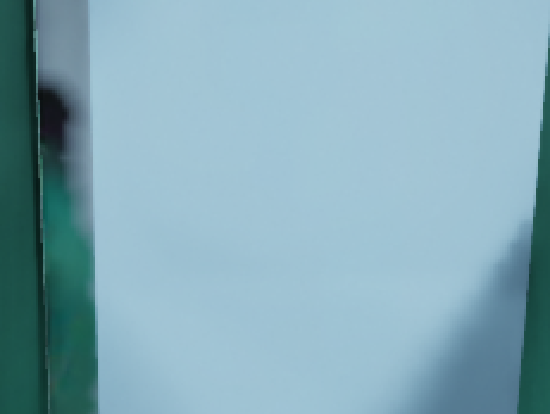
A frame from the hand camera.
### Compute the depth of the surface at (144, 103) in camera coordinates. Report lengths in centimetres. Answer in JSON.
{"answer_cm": 13.6}

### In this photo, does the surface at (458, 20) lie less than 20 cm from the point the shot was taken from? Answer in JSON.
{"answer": true}

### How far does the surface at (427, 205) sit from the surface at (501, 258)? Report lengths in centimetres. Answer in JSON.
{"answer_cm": 1.5}

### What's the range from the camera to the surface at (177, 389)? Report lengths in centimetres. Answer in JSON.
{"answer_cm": 14.8}

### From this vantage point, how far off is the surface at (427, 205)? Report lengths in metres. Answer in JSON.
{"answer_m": 0.141}

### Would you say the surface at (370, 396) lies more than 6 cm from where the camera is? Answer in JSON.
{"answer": true}

